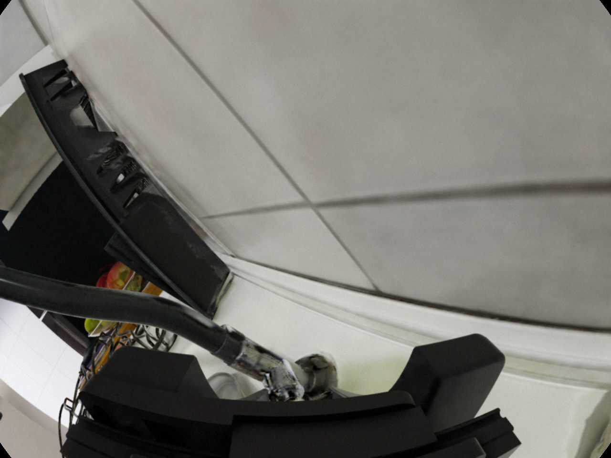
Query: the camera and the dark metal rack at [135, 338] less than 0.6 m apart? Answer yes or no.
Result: yes
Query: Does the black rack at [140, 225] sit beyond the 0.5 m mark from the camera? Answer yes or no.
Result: no
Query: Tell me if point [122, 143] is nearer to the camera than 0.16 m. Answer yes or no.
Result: no
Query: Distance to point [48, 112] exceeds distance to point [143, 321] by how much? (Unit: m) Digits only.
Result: 0.077
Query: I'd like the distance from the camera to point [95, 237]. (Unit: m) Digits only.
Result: 0.781
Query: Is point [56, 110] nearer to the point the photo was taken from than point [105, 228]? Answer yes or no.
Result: yes
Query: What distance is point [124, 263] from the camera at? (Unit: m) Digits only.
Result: 0.254
